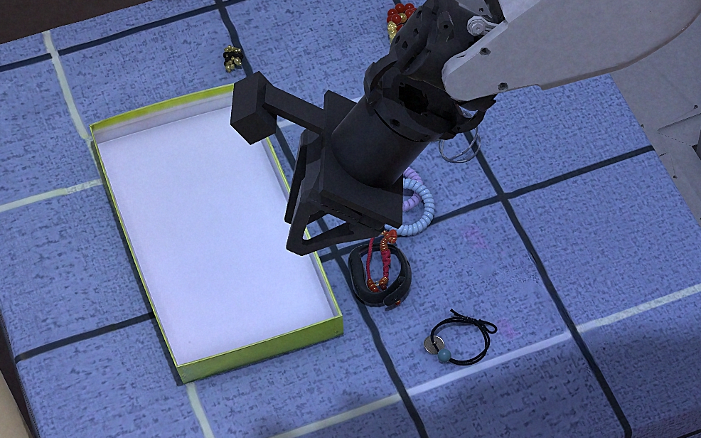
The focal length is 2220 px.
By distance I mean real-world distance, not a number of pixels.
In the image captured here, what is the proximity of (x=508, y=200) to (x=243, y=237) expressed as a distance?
0.820 feet

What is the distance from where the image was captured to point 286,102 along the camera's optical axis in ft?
5.083

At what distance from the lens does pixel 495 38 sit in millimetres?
1456

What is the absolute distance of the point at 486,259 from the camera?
2040 millimetres

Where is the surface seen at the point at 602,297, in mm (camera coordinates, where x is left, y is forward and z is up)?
(-229, 2014, -71)

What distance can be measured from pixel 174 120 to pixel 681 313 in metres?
0.516

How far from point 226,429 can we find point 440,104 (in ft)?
1.639

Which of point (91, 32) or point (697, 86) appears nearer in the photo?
point (91, 32)

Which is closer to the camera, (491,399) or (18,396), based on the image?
(491,399)

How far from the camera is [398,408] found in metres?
1.952

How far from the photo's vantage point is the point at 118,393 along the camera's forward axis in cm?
196.3

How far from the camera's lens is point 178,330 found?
1997 mm

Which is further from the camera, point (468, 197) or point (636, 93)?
point (636, 93)

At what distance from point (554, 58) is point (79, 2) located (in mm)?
1463

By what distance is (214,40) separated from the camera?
218.6cm

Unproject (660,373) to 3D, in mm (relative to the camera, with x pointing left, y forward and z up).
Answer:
(-274, 1967, -137)

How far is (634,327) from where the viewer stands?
1995mm
